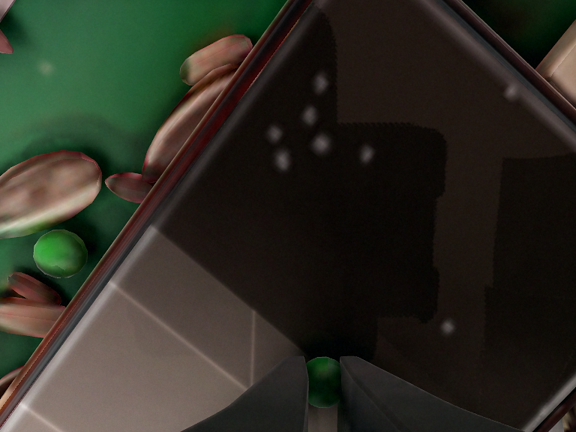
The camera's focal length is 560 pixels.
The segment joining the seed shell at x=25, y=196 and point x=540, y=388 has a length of 88 mm.
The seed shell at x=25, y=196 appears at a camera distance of 89 mm.
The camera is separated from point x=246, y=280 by 83 mm.
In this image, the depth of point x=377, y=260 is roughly 83 mm.
